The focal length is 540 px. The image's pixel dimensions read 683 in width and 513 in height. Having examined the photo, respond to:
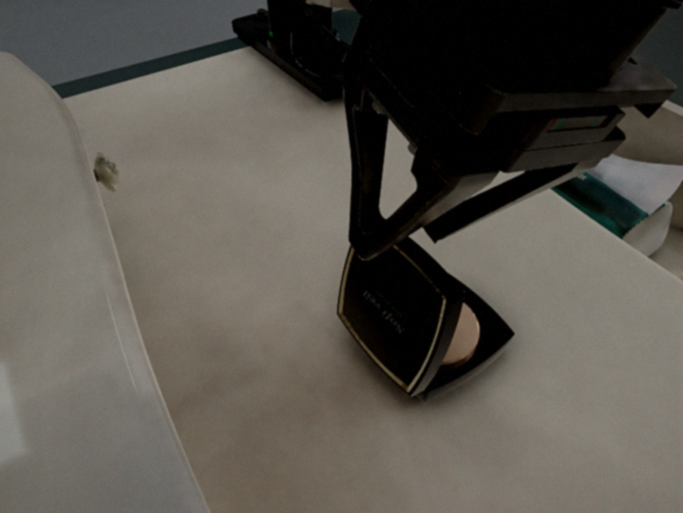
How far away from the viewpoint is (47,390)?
16.6cm

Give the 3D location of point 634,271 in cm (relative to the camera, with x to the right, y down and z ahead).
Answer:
(17.8, 0.9, 32.8)

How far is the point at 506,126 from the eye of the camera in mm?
153

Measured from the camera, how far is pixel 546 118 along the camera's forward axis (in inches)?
5.71

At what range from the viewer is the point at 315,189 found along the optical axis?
393mm

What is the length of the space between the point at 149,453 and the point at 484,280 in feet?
0.74

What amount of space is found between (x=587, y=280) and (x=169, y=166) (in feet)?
1.01

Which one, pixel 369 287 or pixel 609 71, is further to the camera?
pixel 369 287

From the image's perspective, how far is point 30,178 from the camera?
9.69 inches

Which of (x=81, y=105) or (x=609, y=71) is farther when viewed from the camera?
(x=81, y=105)

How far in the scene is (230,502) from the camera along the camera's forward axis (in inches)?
9.24

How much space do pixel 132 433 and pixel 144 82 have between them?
445 mm

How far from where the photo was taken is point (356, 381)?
277mm

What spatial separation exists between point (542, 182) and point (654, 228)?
0.37 meters

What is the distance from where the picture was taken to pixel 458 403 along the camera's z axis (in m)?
0.27

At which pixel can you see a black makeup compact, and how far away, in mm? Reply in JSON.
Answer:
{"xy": [435, 317], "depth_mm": 223}

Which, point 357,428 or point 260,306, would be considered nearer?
point 357,428

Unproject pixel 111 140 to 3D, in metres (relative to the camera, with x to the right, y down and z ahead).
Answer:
(-0.191, -0.096, 0.447)
